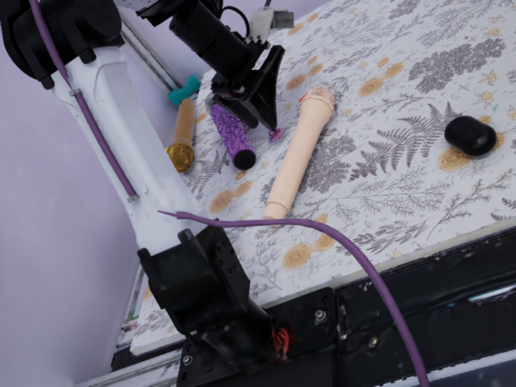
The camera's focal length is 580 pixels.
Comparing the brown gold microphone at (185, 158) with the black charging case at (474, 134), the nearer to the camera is the black charging case.
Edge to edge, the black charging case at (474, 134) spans 0.041 meters.
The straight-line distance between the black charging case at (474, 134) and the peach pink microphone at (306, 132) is 0.247 meters.
